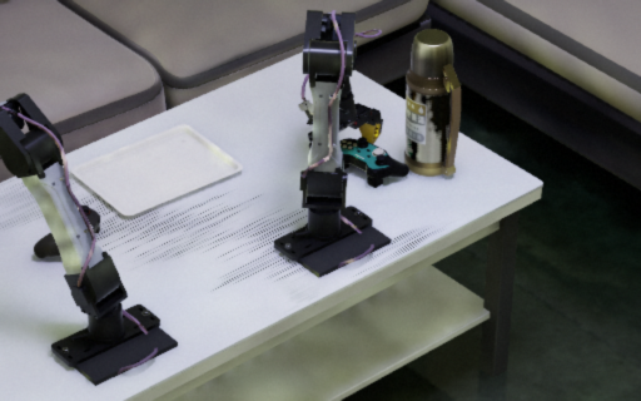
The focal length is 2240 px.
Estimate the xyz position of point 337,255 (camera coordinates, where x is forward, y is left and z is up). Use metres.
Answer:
(4.249, -0.032, -0.103)

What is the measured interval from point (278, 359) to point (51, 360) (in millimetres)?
647

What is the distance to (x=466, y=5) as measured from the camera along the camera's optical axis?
17.594ft

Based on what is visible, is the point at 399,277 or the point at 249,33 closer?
the point at 399,277

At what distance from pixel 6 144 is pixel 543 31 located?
171.0 centimetres

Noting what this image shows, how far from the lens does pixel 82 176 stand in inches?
176.13

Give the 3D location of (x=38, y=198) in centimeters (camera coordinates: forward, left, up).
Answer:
(392.3, 49.4, 0.3)

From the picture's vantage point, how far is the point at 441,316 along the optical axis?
4626 millimetres

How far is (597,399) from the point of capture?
4.669 m

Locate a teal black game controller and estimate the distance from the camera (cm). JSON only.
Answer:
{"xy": [383, 168], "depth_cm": 443.5}

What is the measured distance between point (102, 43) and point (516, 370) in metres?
1.196

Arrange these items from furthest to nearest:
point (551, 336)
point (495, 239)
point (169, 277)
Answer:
point (551, 336), point (495, 239), point (169, 277)

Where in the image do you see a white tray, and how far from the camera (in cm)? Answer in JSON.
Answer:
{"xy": [168, 171], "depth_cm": 449.2}

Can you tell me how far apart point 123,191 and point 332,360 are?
540 mm

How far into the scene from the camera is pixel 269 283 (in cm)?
418.7

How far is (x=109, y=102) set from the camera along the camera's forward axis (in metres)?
4.886

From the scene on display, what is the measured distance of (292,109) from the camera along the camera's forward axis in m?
4.694

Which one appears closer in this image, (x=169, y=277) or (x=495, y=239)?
(x=169, y=277)

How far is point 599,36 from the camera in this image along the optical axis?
16.770ft
